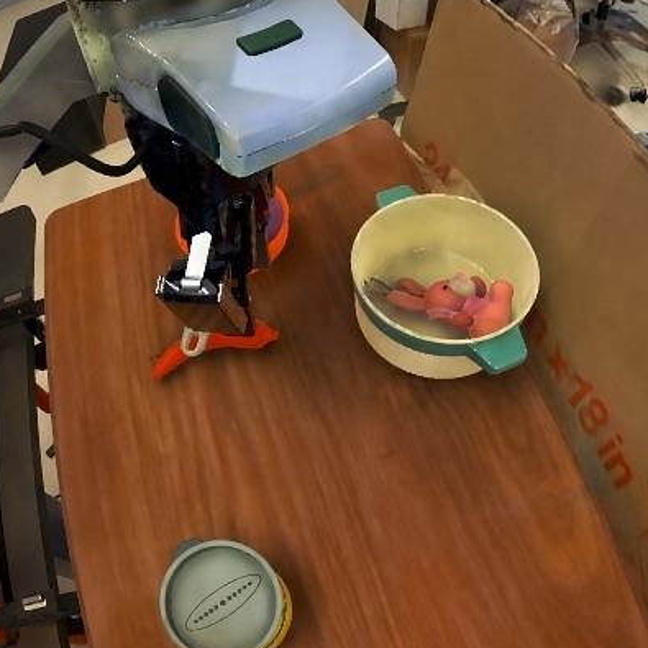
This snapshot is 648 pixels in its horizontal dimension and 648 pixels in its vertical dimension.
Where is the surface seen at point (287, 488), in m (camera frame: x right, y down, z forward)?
(-0.024, 0.104, 0.351)

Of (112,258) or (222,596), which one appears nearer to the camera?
(222,596)

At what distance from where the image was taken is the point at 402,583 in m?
0.31

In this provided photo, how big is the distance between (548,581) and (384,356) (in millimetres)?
183

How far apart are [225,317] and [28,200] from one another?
5.561ft

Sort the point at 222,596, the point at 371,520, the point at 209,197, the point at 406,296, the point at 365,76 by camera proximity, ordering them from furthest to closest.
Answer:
the point at 406,296 → the point at 371,520 → the point at 222,596 → the point at 209,197 → the point at 365,76

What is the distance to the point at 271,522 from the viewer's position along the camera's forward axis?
0.34 m

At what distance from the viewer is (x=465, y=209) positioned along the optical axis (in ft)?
1.31

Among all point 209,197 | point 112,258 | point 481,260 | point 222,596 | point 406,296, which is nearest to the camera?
point 209,197

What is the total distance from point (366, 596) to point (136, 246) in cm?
33.3

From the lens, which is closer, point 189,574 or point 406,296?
point 189,574

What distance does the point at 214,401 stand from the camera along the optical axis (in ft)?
1.27

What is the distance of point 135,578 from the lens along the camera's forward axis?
32.3cm

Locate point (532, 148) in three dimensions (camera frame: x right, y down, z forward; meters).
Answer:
(0.143, -0.126, 0.370)

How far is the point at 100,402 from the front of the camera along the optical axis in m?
0.39

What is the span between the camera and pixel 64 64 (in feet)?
0.69

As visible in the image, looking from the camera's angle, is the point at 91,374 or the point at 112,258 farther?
the point at 112,258

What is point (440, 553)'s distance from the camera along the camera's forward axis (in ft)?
1.06

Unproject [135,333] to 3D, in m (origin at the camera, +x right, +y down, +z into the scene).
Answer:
(-0.144, 0.005, 0.421)

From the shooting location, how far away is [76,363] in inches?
16.19

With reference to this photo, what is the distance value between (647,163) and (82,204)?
1.533 feet

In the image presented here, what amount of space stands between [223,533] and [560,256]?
0.29 m

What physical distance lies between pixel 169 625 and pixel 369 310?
0.715ft
